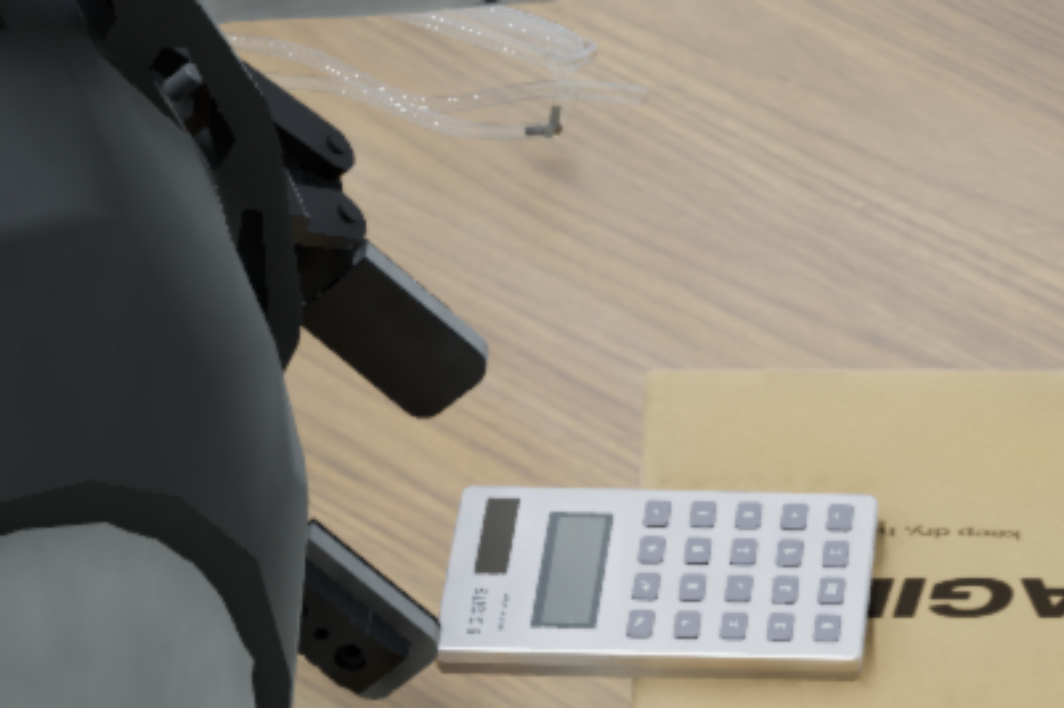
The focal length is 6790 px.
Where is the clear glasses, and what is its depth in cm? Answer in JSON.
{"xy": [468, 27], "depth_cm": 164.2}
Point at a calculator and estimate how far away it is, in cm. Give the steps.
Location: (603, 597)
Edge pixels: (446, 579), (870, 589)
Span in the image = sqrt((870 - 446)^2 + (589 - 579)^2) = 424 px
Real span: about 8.6 cm
Depth = focal length * real span / span in the image = 6790 * 8.6 / 424 = 137.7 cm
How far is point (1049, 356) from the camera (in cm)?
160.1
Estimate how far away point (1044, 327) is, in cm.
161.0
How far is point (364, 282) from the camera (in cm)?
139.3
